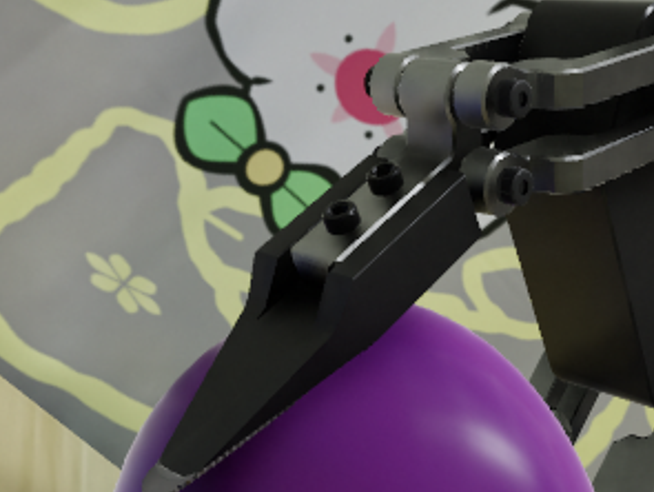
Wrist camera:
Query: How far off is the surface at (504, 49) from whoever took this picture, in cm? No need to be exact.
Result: about 20 centimeters
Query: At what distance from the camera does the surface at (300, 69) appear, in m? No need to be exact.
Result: about 0.56 meters
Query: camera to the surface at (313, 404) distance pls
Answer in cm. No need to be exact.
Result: about 15 centimeters
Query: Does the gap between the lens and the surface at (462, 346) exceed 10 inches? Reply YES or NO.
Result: NO
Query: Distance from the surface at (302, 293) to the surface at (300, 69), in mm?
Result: about 413 millimeters
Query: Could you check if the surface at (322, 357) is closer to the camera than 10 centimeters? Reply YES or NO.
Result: NO
